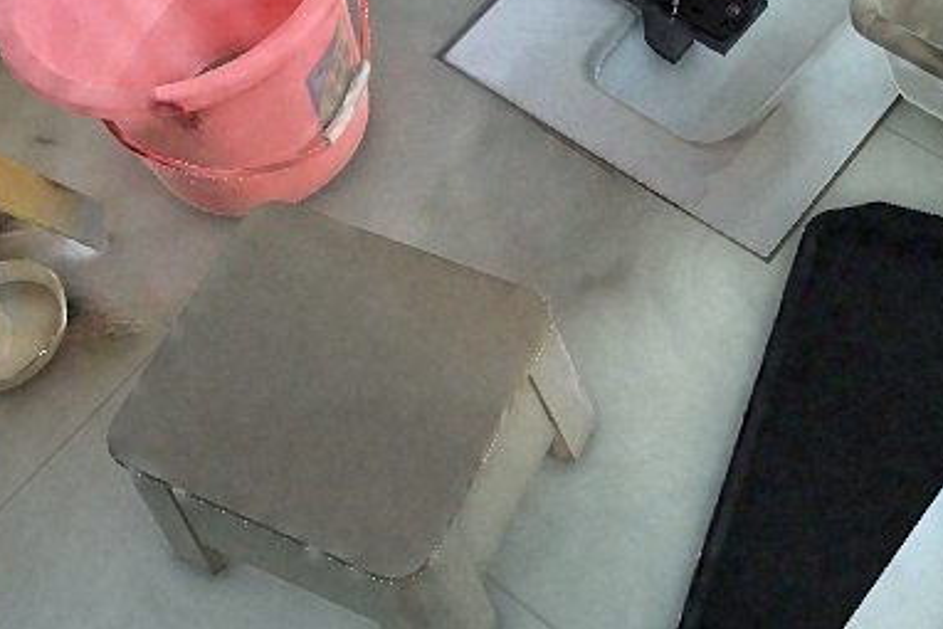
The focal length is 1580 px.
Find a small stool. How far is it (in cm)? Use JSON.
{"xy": [351, 405], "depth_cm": 127.0}
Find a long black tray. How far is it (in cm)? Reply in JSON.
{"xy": [857, 316], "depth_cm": 149.1}
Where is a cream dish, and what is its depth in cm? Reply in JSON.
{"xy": [13, 297], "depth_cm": 160.8}
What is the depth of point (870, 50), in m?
1.663
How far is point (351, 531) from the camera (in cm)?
121.1
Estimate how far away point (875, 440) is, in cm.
142.5
